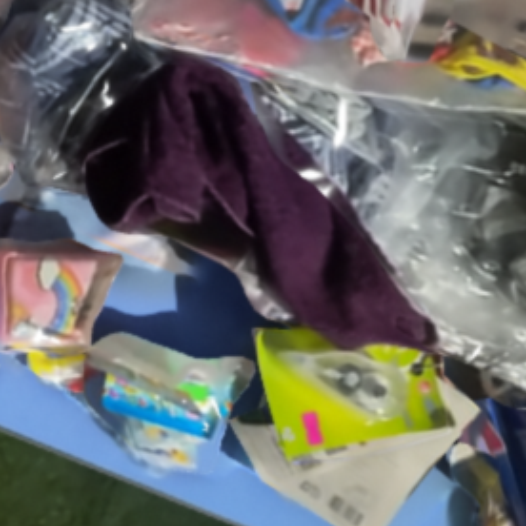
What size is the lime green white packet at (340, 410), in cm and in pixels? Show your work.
Physical size: about 15.4 cm
Opposite edges: (257, 358), (431, 468)
Apparent size = sqrt((431 - 257)^2 + (468 - 358)^2) = 206 px
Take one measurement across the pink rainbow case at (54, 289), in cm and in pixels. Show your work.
Physical size: about 7.9 cm
Opposite edges: (53, 354), (56, 240)
Apparent size = sqrt((56 - 53)^2 + (354 - 240)^2) = 114 px
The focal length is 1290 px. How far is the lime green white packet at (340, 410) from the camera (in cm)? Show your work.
Distance from the camera = focal length * physical size / apparent size = 1290 * 15.4 / 206 = 96.4 cm
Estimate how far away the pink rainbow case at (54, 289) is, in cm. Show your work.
Distance from the camera = focal length * physical size / apparent size = 1290 * 7.9 / 114 = 89.4 cm
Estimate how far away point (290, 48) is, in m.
0.86
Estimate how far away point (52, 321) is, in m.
0.88
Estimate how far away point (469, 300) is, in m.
0.94
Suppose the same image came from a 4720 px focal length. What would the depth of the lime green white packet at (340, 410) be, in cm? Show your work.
Distance from the camera = focal length * physical size / apparent size = 4720 * 15.4 / 206 = 352.9 cm
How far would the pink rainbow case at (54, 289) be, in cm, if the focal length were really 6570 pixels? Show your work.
Distance from the camera = focal length * physical size / apparent size = 6570 * 7.9 / 114 = 455.3 cm
